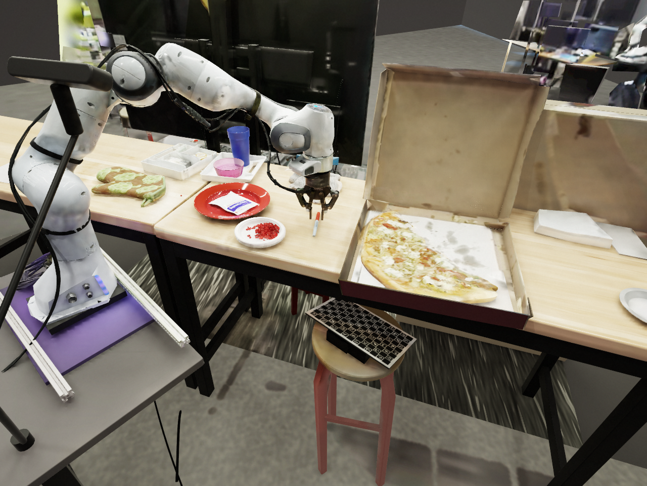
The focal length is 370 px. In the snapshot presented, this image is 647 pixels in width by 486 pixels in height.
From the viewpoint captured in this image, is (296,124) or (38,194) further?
(296,124)

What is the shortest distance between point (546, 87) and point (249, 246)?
3.225ft

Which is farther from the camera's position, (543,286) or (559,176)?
(559,176)

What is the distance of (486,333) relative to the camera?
39.96 inches

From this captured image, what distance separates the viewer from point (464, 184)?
4.140 feet

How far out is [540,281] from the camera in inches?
41.42

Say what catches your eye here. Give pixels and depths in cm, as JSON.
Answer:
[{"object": "checkered board", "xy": [382, 346], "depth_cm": 117.9}, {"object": "cardboard pizza box", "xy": [425, 158], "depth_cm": 126.3}, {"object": "red plate", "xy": [203, 209], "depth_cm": 125.8}, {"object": "blue cup", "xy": [242, 133], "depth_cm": 148.1}, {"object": "stool", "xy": [329, 357], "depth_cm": 118.5}]

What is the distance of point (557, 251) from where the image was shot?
46.20 inches

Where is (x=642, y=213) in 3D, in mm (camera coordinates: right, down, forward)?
(1085, -101, 1275)

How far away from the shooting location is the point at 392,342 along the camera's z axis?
47.49 inches

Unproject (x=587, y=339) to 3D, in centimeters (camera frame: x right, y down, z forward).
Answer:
(63.9, 23.3, 90.9)

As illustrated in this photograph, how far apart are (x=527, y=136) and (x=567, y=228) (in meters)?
0.329

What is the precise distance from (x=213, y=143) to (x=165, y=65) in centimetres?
128.6

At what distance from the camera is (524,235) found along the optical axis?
124.1 centimetres

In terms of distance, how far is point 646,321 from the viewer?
3.014ft

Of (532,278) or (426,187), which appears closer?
(532,278)

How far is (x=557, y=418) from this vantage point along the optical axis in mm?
1470

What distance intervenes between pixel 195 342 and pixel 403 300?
0.956m
